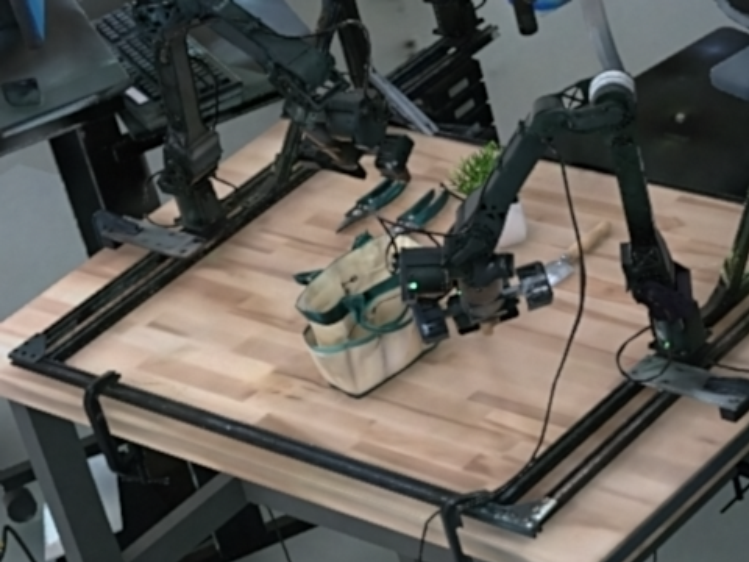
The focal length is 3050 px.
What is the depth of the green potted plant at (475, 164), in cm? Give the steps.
Physical size ≈ 7.5 cm
Opposite edges: (453, 185), (492, 150)
Apparent size = sqrt((492 - 453)^2 + (185 - 150)^2) = 52 px
Depth = focal length * physical size / apparent size = 3050 * 7.5 / 52 = 439.9 cm
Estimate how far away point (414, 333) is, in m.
4.14
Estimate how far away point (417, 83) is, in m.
4.82
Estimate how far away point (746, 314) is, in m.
4.05
